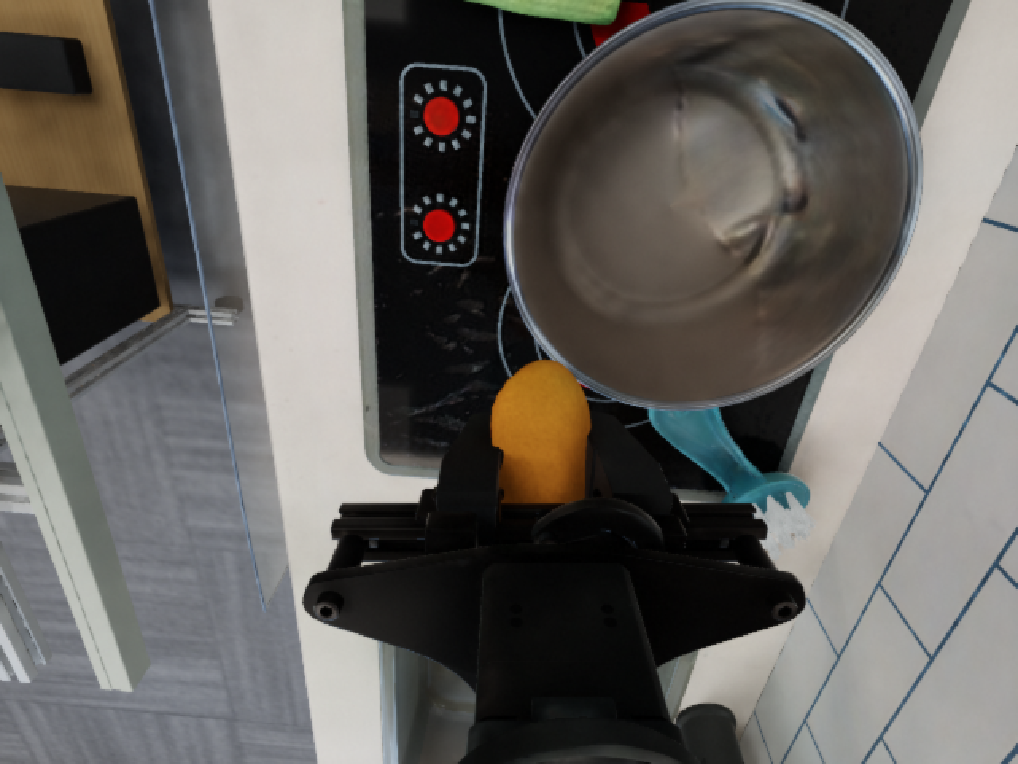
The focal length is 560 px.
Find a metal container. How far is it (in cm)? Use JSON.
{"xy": [797, 214], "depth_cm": 20.0}
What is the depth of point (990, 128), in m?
0.194
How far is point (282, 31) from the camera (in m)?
0.189
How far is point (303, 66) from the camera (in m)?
0.193
